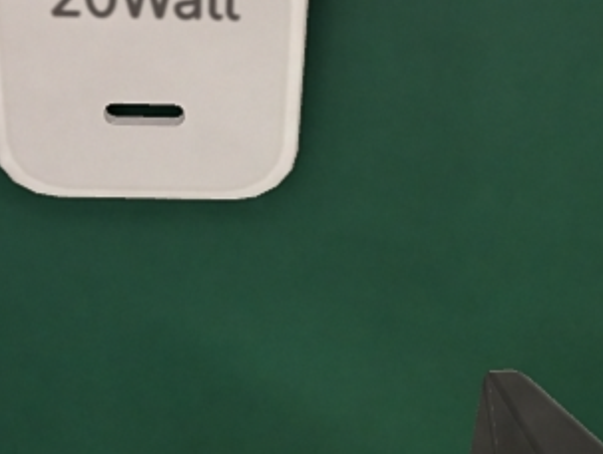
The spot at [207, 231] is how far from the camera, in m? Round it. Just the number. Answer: 0.14
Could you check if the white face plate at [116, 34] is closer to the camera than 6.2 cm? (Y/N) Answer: N.
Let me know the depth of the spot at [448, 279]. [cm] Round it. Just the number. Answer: 15
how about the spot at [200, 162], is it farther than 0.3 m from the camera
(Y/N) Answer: N.
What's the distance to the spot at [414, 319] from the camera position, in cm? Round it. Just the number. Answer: 15
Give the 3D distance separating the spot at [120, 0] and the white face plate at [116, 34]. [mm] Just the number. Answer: 4
